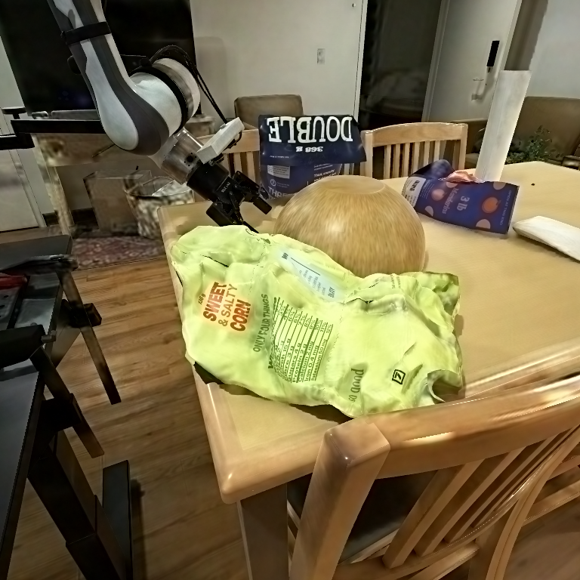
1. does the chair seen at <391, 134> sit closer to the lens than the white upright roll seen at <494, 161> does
no
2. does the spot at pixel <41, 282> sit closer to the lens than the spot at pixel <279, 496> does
no
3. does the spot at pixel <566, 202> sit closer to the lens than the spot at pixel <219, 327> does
no
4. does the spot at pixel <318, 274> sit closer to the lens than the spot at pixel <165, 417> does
yes
